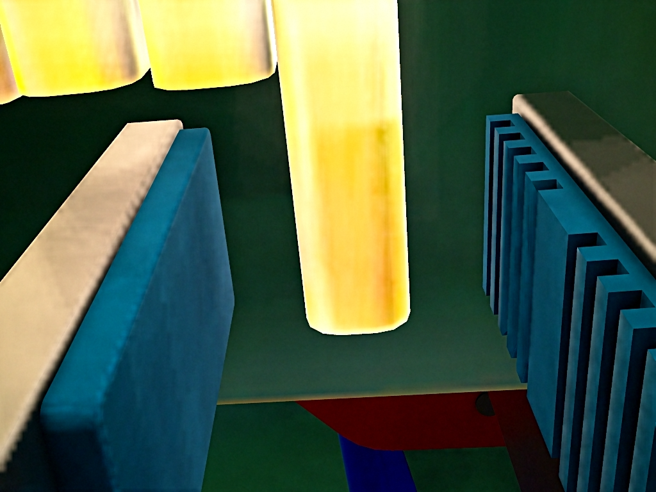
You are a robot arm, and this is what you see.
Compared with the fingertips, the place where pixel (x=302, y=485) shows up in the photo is lower.
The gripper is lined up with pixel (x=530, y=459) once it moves 10.7 cm to the right and 24.4 cm down.
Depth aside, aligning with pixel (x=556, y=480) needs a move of 10.6 cm to the right and 22.1 cm down.
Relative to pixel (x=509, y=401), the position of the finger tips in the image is higher.
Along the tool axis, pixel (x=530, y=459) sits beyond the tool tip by 23.1 cm.
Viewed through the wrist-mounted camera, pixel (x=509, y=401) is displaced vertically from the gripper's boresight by 24.4 cm down.
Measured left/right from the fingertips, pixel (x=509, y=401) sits 10.7 cm to the right.
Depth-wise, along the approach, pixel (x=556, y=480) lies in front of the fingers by 19.1 cm.
